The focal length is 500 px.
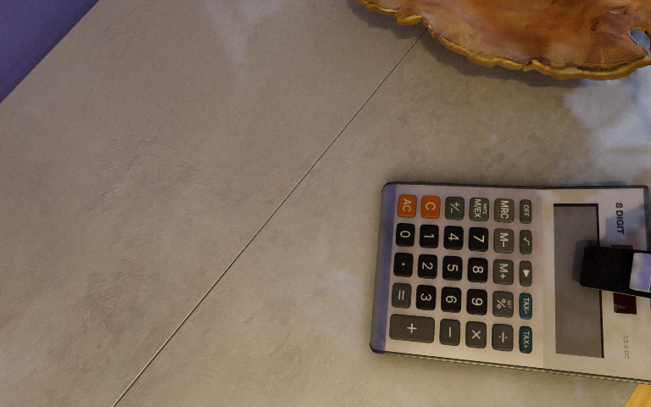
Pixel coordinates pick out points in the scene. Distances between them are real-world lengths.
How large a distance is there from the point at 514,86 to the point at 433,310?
0.511 ft

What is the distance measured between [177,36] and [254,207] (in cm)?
14.7

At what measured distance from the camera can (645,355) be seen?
0.25 metres

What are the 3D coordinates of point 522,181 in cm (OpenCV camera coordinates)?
(12.1, -1.3, 30.7)

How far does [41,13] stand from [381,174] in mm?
276

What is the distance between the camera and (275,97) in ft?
1.13

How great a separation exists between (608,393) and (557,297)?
0.06 m

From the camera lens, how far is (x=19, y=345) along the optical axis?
1.055 ft

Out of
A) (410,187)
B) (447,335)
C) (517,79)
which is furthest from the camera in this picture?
(517,79)

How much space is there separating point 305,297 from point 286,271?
0.065 ft

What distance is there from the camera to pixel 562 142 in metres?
0.31

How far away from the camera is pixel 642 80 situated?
1.032ft

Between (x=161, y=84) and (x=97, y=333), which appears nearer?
(x=97, y=333)

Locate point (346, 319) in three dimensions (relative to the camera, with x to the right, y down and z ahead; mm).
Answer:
(12, 69, 299)

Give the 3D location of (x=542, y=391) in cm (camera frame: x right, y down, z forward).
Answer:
(11.9, 10.3, 27.5)

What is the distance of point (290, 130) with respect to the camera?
1.107 ft

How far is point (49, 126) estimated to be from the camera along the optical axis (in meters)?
0.36

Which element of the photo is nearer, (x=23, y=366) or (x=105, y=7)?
(x=23, y=366)

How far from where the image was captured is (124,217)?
1.103ft

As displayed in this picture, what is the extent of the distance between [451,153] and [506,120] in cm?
4.1

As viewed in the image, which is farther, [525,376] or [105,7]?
[105,7]

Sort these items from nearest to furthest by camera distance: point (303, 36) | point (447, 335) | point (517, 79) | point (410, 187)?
point (447, 335) < point (410, 187) < point (517, 79) < point (303, 36)

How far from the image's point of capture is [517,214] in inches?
11.28
